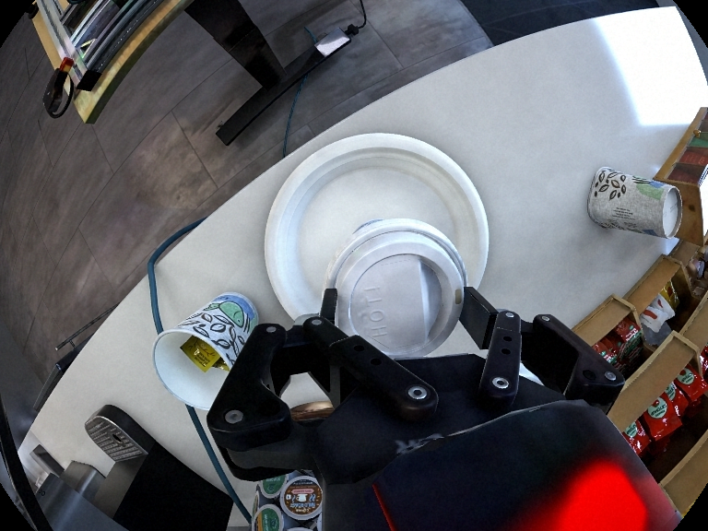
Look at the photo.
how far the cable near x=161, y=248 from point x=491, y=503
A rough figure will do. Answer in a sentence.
The distance of the cable near x=161, y=248 from point x=491, y=503 is about 39 cm.
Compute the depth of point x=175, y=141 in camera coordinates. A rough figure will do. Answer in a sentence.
The z-distance from the camera to point x=175, y=141 is 101 cm.
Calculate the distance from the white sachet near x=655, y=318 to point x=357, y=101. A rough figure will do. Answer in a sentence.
The distance from the white sachet near x=655, y=318 to point x=357, y=101 is 113 cm.
